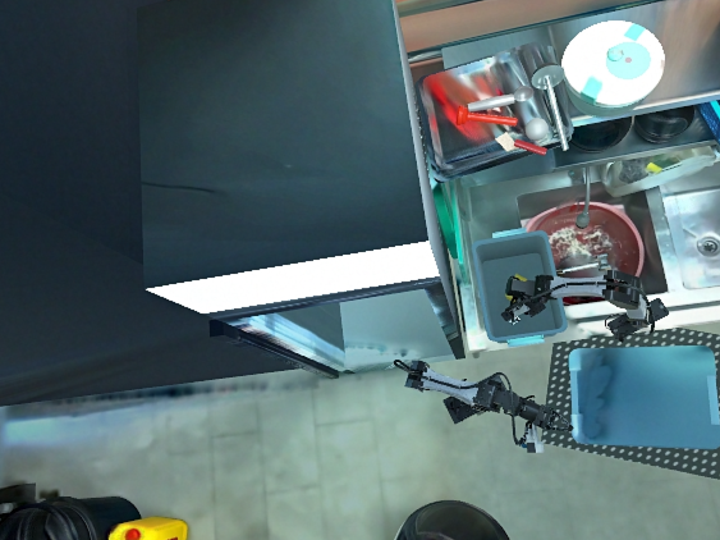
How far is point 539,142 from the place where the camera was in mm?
1714

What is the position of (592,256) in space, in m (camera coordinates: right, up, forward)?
(0.963, 0.056, 2.698)

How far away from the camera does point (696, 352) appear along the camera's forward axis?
1787 millimetres

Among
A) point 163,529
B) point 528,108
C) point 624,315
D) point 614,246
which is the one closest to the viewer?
point 528,108

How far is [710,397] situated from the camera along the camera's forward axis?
1750mm

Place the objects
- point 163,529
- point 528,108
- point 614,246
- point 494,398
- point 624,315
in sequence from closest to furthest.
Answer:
1. point 528,108
2. point 494,398
3. point 624,315
4. point 614,246
5. point 163,529

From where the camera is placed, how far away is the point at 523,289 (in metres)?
2.128

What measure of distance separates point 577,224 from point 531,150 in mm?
668

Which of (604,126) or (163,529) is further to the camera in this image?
(163,529)

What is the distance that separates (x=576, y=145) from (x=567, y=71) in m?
0.333

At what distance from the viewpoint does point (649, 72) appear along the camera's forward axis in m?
1.611

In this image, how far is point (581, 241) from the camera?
2.723 meters

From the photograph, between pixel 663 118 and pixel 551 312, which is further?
pixel 551 312

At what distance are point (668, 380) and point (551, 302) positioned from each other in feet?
1.931

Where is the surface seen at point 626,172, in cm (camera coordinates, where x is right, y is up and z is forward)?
(95.2, 34.9, 233.7)

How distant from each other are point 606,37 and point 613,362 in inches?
35.01

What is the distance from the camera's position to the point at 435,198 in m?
2.135

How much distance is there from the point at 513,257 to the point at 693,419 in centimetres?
87.8

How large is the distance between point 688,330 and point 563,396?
0.642 metres

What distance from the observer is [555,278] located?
2.049 meters

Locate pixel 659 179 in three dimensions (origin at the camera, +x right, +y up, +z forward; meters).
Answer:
(1.073, 0.323, 2.347)

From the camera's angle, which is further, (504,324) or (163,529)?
(163,529)

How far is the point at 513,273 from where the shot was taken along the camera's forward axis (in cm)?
242.6
